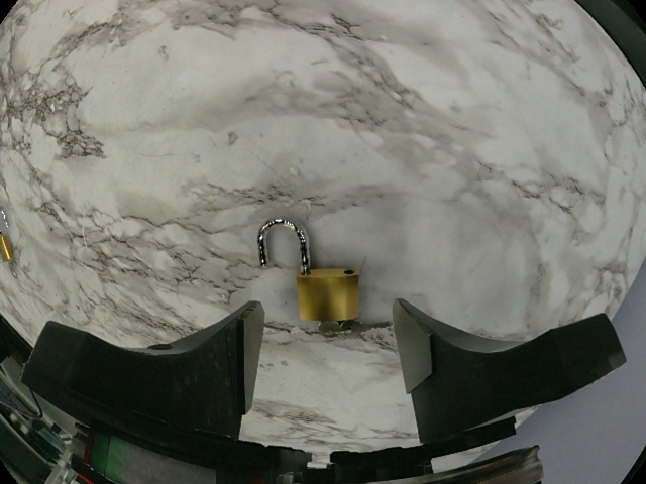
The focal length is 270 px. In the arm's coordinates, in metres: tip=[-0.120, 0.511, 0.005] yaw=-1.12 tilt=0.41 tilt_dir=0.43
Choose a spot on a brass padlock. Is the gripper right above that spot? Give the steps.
Brass padlock: pixel (331, 288)
Where the gripper would land: (325, 284)
Offset right in the image ≈ 0.004 m
Offset up in the image ≈ -0.003 m
Image right, in the arm's axes = (cos(yaw), sin(yaw)) = (cos(-1.12), sin(-1.12)) = (0.436, -0.900)
Image up, in the arm's axes = (-sin(yaw), cos(yaw)) = (0.900, 0.436)
Move = offset right × image right + offset up × image up = 0.004 × (0.436, -0.900) + (-0.003) × (0.900, 0.436) = (-0.001, -0.005) m
Goal = tip + move = (-0.120, 0.511) + (-0.001, -0.005) = (-0.121, 0.506) m
Length of the move = √((-0.001)² + (-0.005)²) = 0.005 m
Lined up (within 0.02 m)? 0.005 < 0.02, so yes
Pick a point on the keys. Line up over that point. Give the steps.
Keys: pixel (360, 326)
Where the gripper would land: (325, 284)
Offset right in the image ≈ 0.023 m
Offset up in the image ≈ -0.040 m
Image right, in the arm's axes = (cos(yaw), sin(yaw)) = (cos(-1.12), sin(-1.12)) = (0.436, -0.900)
Image up, in the arm's axes = (-sin(yaw), cos(yaw)) = (0.900, 0.436)
Move = offset right × image right + offset up × image up = 0.023 × (0.436, -0.900) + (-0.040) × (0.900, 0.436) = (-0.026, -0.038) m
Goal = tip + move = (-0.120, 0.511) + (-0.026, -0.038) = (-0.146, 0.473) m
Length of the move = √((-0.026)² + (-0.038)²) = 0.046 m
Lined up before the move (within 0.02 m)? 0.046 ≥ 0.02, so no
